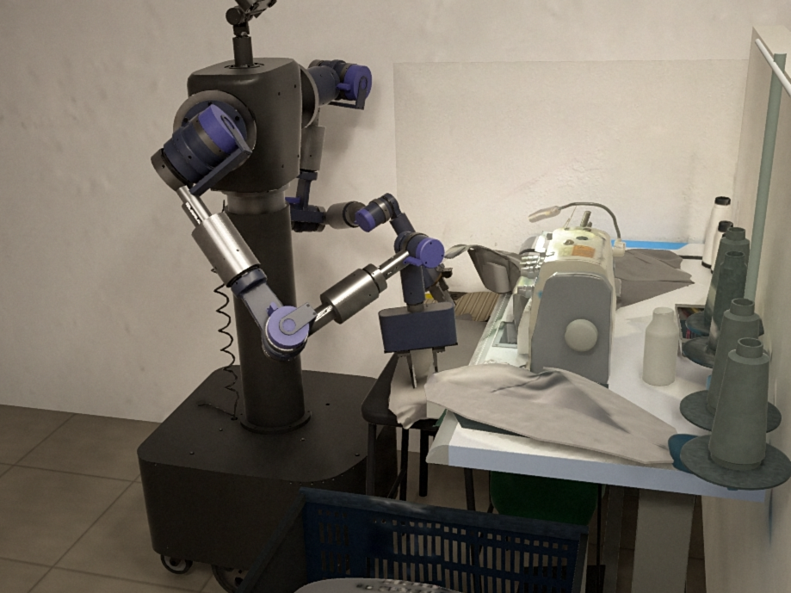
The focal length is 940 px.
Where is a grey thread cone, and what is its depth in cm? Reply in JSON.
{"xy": [737, 401], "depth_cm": 122.0}
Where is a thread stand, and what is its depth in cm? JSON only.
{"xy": [770, 141], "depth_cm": 133.5}
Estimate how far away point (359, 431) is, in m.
2.413
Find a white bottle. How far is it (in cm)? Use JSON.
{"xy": [661, 335], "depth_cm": 174.1}
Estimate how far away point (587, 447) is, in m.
1.550
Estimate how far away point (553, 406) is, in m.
1.658
